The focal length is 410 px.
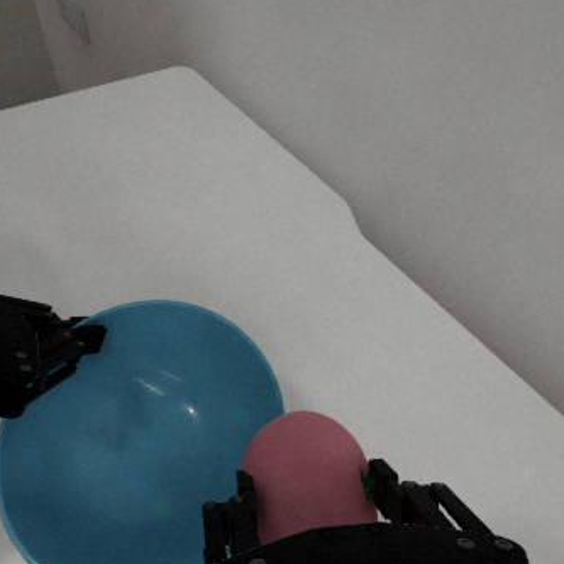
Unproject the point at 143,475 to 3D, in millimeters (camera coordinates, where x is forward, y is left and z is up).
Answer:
(263, 89, -121)

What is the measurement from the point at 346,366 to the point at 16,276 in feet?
1.083

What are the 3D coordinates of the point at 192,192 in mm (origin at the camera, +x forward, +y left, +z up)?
(491, 112, 112)

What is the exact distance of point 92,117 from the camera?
0.545 meters

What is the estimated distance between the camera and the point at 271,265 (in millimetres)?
446

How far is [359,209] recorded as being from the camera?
0.533m

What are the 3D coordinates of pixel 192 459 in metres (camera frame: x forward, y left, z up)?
(0.272, 0.060, -0.114)

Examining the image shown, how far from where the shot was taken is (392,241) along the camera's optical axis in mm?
516

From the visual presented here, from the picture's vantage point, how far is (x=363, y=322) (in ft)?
1.388

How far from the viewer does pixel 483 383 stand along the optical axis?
406 mm

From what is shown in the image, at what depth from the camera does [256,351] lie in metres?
0.253

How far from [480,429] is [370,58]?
366 millimetres

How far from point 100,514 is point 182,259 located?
248 mm

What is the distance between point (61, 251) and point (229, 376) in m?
0.253

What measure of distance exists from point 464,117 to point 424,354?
22.1 centimetres

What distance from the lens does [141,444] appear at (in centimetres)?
27.2

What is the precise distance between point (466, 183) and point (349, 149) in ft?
0.485

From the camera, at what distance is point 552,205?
0.357 m
